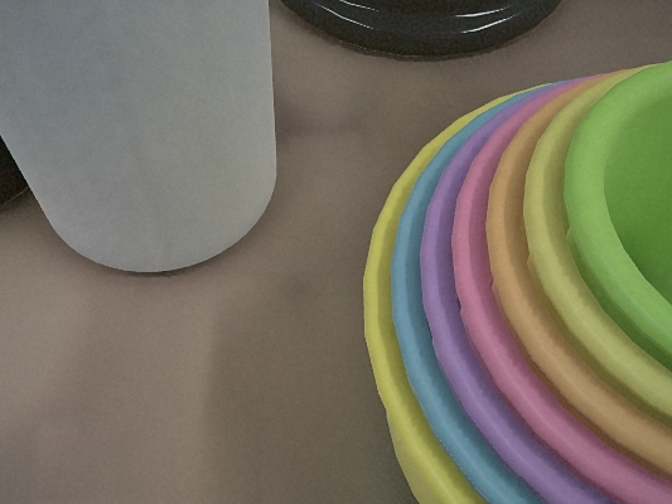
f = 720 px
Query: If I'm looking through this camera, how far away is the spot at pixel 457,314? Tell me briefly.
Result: The distance between the lens and the spot at pixel 457,314 is 8.6cm.
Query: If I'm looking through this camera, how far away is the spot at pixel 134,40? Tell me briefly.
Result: The distance between the lens and the spot at pixel 134,40 is 9.0cm.
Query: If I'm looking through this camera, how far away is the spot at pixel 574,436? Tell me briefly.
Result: The distance between the lens and the spot at pixel 574,436 is 7.5cm.
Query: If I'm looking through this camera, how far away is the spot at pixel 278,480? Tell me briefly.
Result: The distance between the lens and the spot at pixel 278,480 is 12.3cm.
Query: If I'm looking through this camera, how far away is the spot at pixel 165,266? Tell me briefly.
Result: The distance between the lens and the spot at pixel 165,266 is 13.8cm.
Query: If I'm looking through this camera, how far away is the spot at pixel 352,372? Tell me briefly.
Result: The distance between the lens and the spot at pixel 352,372 is 13.4cm.
